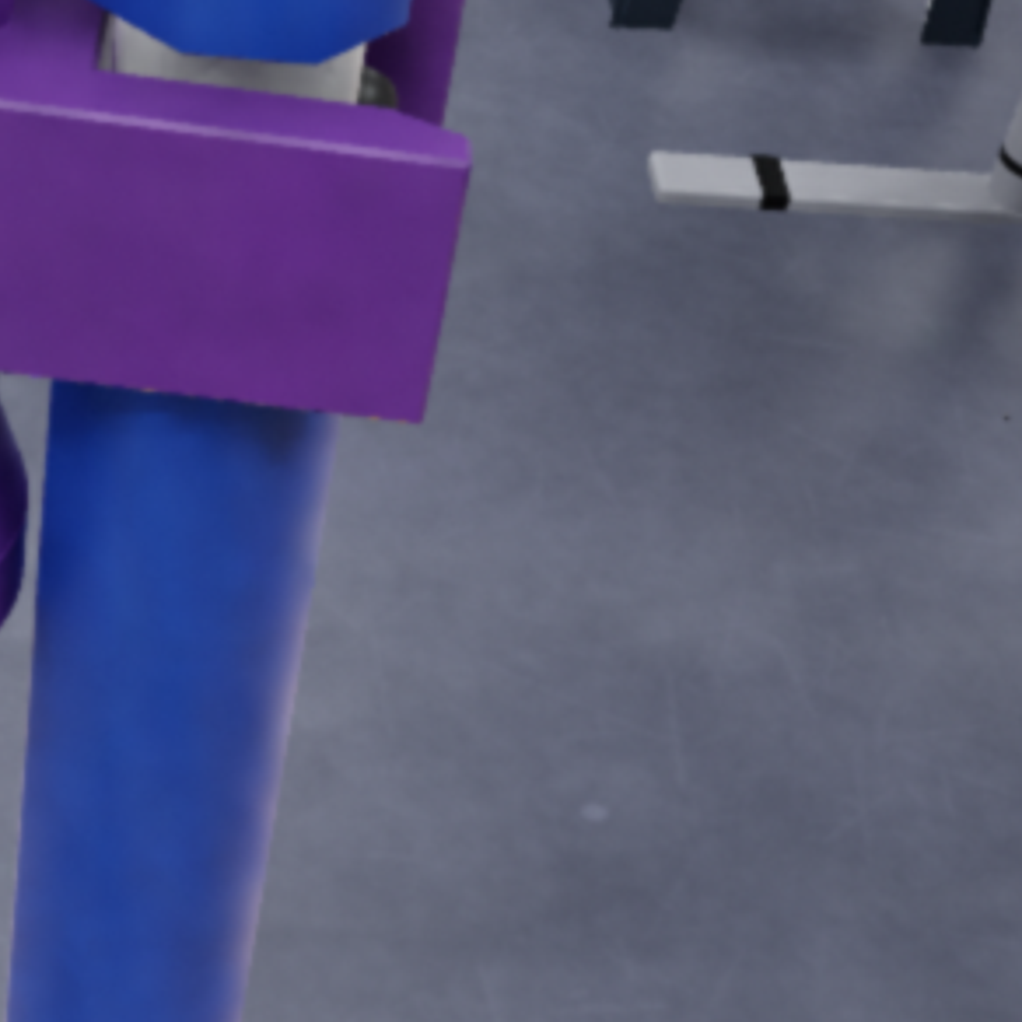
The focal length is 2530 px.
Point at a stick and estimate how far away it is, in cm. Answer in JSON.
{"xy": [166, 715], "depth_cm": 14.8}
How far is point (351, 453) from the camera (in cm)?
184.7
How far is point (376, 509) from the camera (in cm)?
181.1
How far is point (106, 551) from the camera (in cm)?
14.1
